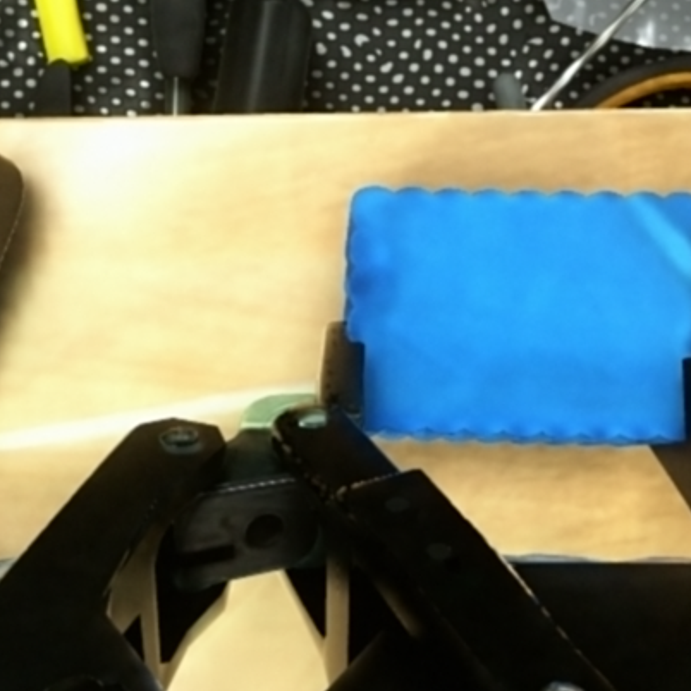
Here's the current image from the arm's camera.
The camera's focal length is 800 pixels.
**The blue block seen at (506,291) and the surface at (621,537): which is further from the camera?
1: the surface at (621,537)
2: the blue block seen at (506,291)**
1

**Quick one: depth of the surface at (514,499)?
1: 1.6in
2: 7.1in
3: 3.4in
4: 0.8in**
2

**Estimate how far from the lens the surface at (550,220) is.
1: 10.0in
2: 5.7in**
2

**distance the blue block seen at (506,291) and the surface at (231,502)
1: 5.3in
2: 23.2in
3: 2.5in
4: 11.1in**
3

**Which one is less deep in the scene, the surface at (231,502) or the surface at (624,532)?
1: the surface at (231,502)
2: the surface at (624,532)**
1

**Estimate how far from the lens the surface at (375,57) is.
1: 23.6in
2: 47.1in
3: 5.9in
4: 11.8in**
4

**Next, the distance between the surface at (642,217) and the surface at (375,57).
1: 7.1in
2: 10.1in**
1

